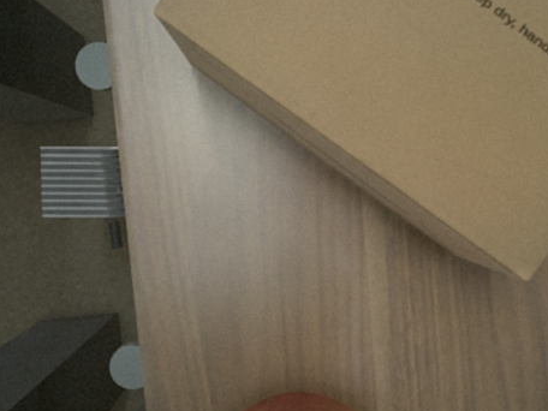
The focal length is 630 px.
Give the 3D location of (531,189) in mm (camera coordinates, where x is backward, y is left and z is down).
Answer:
(-200, -83, -5)

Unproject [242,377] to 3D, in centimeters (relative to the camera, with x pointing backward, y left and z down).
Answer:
(-29.2, 1.5, 8.1)

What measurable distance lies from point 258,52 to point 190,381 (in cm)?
16.4

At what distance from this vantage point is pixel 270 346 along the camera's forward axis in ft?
0.96

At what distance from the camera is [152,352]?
291 mm

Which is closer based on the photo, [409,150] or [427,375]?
[409,150]

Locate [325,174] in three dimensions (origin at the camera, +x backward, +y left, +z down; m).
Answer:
(-0.288, -0.023, -0.014)

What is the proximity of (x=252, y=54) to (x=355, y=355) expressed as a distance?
0.513 feet

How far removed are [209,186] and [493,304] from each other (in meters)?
0.14

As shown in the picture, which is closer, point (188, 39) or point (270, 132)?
point (188, 39)

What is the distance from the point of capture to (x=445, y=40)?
196 mm

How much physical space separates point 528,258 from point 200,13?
131 mm

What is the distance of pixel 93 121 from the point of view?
1145mm

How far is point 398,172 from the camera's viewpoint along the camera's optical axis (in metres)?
0.20

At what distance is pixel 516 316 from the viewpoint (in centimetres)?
29.2

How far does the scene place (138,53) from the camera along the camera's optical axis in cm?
28.5

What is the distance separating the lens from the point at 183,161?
11.31 inches

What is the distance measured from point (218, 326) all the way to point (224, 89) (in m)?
0.11

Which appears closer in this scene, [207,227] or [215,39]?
[215,39]

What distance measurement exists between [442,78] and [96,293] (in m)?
1.05

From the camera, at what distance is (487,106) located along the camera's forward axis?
19.8 centimetres
